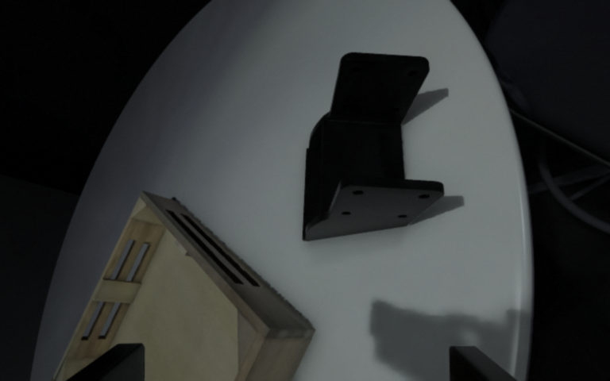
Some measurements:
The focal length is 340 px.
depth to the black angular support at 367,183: 17.5 cm.
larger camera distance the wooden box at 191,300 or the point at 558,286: The point at 558,286.
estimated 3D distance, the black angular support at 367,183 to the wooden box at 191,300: 29.1 cm.
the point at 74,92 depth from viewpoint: 110.1 cm.
